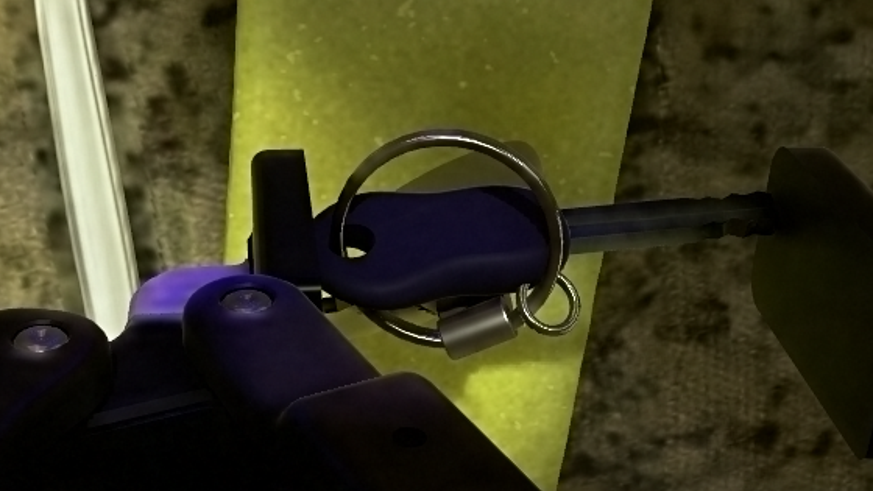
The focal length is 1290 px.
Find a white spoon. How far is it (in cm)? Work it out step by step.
Position in the image: (95, 178)
Edge pixels: (56, 159), (115, 148)
Size in the image = √((115 - 56)² + (159 - 148)²) = 60 px
Physical size ≈ 1.1 cm
Depth = focal length × physical size / size in the image = 1290 × 1.1 / 60 = 23.7 cm
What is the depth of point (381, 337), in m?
0.24
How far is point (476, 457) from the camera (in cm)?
8.9
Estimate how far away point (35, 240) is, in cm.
25.1
